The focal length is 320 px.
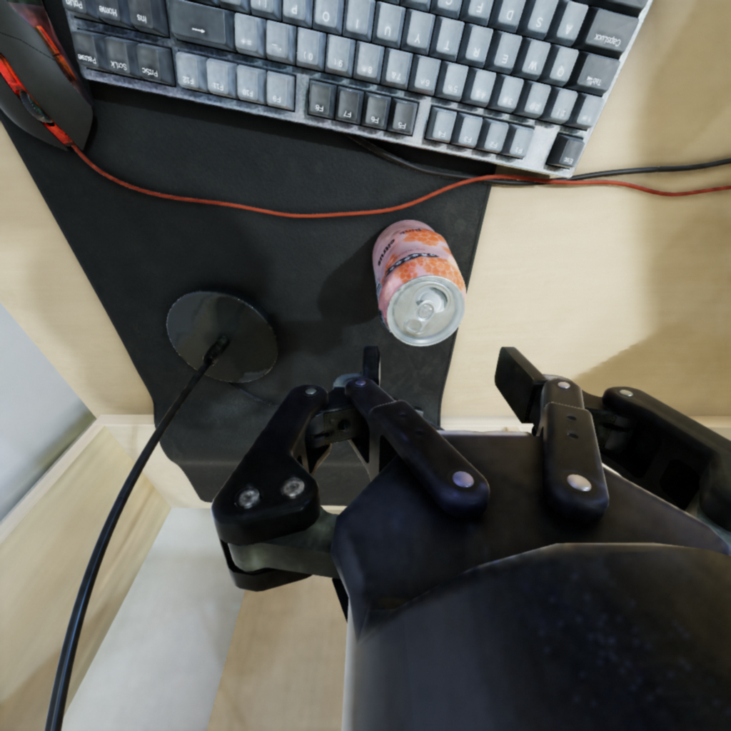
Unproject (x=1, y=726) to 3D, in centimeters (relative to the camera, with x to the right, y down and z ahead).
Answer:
(-38.3, 38.0, 33.3)

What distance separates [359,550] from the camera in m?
0.063

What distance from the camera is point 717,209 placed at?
283mm

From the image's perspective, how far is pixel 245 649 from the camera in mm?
444

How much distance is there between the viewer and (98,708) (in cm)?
42.9

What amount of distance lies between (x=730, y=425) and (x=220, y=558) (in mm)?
818

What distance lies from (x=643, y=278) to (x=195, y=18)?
427 millimetres

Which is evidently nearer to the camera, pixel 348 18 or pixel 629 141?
pixel 348 18

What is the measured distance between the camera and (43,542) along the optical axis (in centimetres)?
37.5

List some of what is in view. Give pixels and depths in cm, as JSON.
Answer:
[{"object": "black desk lamp", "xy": [228, 323], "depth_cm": 34.2}, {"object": "red mouse cable", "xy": [597, 181], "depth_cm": 26.4}, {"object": "pink soda can", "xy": [420, 313], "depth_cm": 22.0}, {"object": "black cable", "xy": [688, 167], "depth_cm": 25.8}]

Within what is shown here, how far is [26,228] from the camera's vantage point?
0.308 metres

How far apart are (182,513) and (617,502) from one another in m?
0.755

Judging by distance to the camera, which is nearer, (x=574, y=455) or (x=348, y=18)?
(x=574, y=455)

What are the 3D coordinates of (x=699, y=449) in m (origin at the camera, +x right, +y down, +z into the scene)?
(0.092, 0.023, 0.086)

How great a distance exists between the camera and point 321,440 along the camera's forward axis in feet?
0.382

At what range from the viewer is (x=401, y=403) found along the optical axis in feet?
0.324

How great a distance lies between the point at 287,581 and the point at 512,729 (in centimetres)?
6.5

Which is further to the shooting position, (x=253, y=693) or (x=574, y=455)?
(x=253, y=693)
